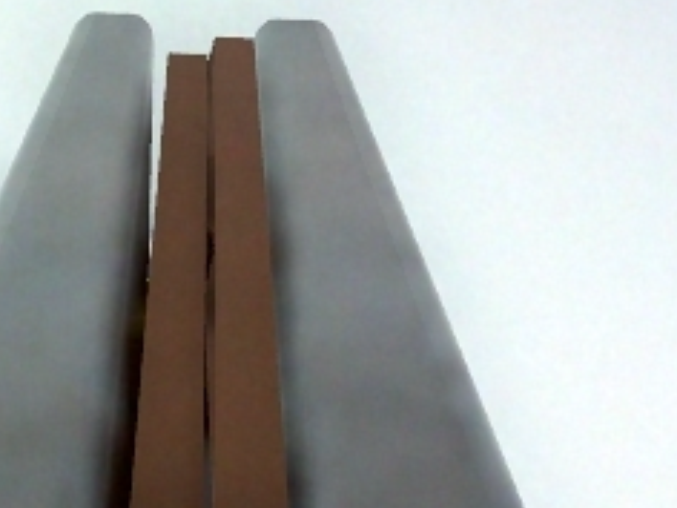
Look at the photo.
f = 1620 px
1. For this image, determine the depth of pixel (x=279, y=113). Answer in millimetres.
70 mm
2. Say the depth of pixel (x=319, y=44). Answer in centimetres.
7.8 cm
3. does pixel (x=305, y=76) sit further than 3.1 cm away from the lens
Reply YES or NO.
YES
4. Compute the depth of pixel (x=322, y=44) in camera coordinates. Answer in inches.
3.1 in
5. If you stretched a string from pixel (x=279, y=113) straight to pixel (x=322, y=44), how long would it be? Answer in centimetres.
1.0 cm
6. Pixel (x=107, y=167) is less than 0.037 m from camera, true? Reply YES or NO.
NO
